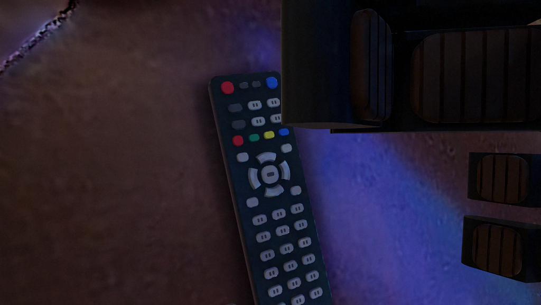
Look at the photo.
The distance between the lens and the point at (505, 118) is 0.06 metres.
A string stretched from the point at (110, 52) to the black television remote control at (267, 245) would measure 0.14 metres.
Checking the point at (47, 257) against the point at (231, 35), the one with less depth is the point at (47, 257).
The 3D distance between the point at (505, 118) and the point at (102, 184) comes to 0.17 metres.
